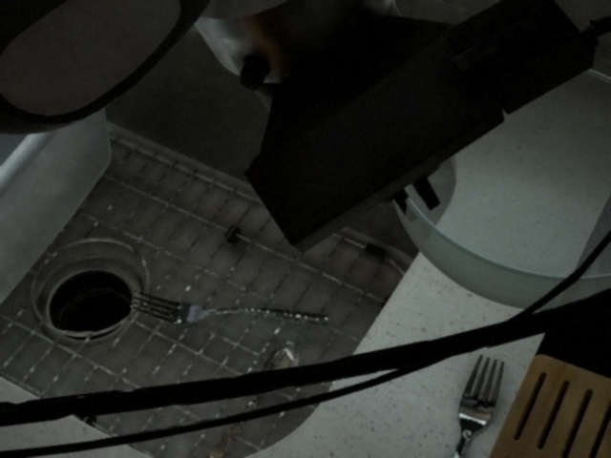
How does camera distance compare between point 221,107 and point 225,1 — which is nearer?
point 225,1

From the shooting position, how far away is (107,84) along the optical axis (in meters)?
0.424

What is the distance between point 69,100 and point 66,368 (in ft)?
2.685

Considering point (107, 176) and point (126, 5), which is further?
point (107, 176)

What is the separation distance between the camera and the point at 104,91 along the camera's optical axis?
0.426 m

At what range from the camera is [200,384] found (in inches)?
15.75

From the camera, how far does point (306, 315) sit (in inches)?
46.54

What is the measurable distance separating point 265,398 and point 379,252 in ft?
0.632

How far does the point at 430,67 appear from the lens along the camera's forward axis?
471mm

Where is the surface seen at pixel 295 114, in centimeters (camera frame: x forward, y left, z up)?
(48.8, 0.4, 4.7)

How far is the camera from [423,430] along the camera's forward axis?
2.856 ft

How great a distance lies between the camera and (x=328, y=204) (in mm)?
469

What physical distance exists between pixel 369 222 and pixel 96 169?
299mm

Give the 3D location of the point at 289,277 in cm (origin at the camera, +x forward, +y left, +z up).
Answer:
(125.2, 1.6, -5.0)

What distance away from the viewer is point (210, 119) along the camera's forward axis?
1263 millimetres

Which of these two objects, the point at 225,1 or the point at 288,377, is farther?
the point at 225,1

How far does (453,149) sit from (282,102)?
0.075 m

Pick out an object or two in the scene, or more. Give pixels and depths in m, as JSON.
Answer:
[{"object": "fork", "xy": [194, 313], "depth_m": 1.196}, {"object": "sink grid", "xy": [368, 247], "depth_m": 1.234}]
